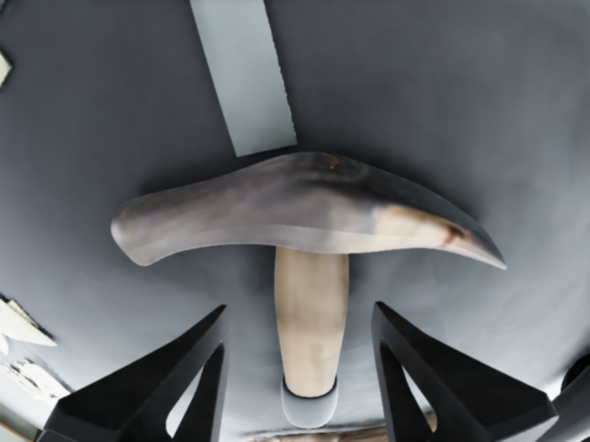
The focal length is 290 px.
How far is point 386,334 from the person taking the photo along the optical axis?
3.57 inches

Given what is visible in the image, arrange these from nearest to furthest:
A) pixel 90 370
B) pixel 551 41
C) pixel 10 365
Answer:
1. pixel 551 41
2. pixel 90 370
3. pixel 10 365

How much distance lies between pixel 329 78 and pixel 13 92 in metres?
0.115

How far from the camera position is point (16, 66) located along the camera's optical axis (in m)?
0.061

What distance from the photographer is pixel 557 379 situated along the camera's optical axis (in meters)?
0.248

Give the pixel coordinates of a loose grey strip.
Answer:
[255, 87]

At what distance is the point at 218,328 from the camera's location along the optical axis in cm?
9.4

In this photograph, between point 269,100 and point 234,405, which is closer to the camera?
point 269,100

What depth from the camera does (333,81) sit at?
0.073m

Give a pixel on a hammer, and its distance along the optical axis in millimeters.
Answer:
(350, 200), 67 millimeters

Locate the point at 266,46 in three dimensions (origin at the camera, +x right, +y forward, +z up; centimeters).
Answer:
(-0.7, 6.5, 4.4)

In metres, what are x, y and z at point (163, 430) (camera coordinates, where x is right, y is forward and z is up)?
(-0.030, 0.050, -0.048)

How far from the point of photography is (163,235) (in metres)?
0.076

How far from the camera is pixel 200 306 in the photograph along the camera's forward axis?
0.127 m

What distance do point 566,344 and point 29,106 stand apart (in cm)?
40.6

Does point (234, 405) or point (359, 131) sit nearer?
point (359, 131)

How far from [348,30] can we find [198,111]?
0.154 ft

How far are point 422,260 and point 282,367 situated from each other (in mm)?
105

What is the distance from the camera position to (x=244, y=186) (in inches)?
2.79
